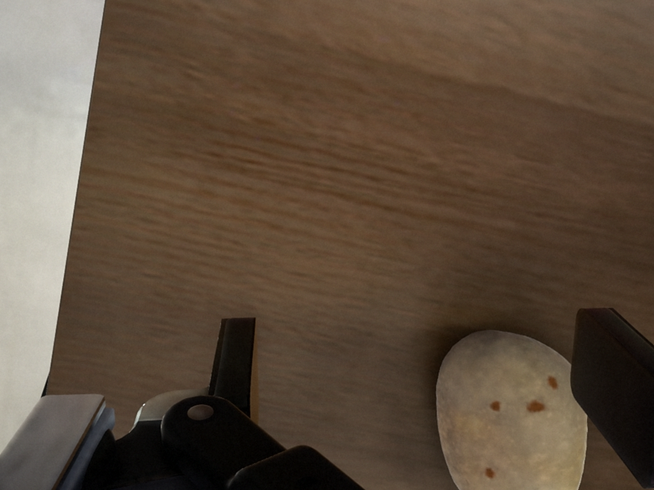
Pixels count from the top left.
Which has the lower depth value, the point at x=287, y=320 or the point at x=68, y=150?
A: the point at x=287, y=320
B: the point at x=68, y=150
A: the point at x=287, y=320
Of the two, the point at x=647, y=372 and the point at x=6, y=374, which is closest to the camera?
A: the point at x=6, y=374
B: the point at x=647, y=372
B: the point at x=647, y=372
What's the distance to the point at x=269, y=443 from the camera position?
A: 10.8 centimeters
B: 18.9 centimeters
A: 10.8 centimeters
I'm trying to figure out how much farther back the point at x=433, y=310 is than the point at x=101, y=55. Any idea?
2.9 centimeters
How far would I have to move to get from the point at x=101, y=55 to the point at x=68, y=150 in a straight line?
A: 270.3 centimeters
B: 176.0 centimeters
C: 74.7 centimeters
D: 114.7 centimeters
C: 74.7 centimeters
